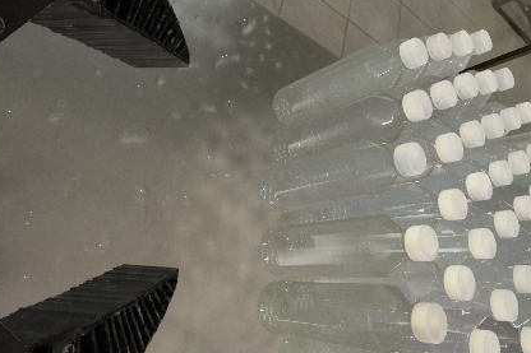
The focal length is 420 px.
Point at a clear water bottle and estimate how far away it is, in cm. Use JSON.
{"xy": [365, 179], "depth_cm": 39.0}
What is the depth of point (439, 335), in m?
0.333
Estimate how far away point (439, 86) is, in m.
0.445
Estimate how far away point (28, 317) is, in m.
0.121
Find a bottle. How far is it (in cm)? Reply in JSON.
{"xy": [298, 306], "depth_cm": 42.0}
